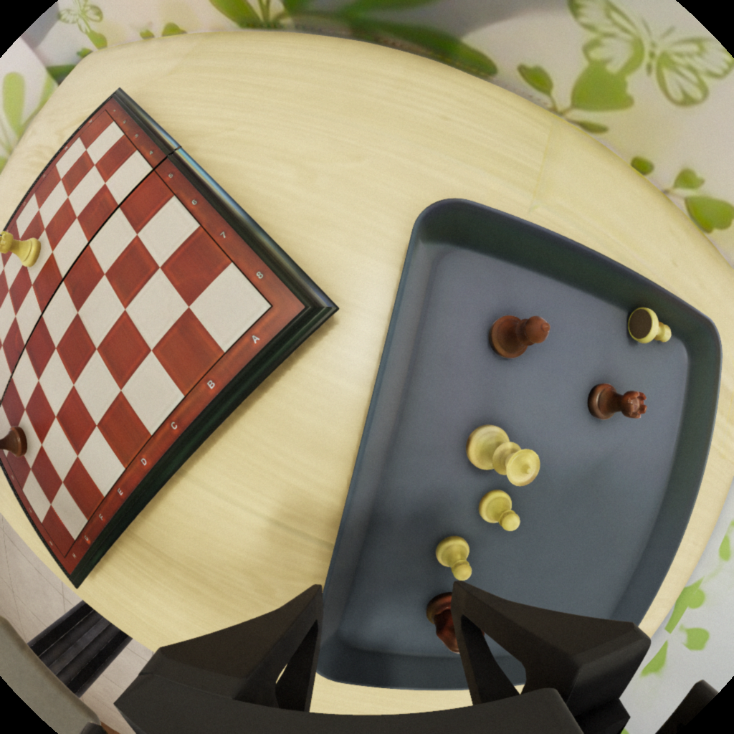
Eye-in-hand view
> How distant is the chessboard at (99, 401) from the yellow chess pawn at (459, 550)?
0.243 meters
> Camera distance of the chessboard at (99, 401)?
0.161 meters
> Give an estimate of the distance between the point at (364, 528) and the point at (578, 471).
0.148 meters
